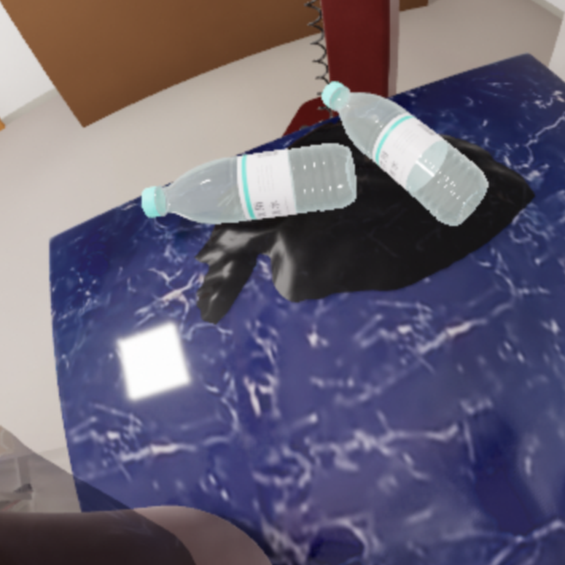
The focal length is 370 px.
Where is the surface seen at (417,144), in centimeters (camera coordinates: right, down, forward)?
(12.7, -12.1, 30.8)

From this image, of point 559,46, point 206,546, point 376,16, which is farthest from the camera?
point 559,46

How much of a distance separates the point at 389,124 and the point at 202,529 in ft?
1.192

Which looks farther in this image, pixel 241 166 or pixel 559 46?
pixel 559 46

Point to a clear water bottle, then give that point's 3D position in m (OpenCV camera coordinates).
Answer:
(209,202), at (-0.066, -0.072, 0.328)

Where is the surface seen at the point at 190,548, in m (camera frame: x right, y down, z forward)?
(-0.042, 0.144, 0.160)

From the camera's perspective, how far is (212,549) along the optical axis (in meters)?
0.176

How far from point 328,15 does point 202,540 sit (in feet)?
2.550

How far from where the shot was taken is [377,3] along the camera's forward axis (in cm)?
51.4

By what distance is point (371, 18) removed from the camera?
1.796 feet

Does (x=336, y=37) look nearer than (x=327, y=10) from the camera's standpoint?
No

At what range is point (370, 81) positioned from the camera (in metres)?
0.689

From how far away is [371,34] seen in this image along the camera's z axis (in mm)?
580

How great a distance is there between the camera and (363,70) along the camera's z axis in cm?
66.9

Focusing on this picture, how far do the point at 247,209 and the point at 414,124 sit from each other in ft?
0.589

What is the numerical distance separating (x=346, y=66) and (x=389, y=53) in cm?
10.1

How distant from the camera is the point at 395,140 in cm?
32.0

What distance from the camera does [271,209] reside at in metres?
0.334
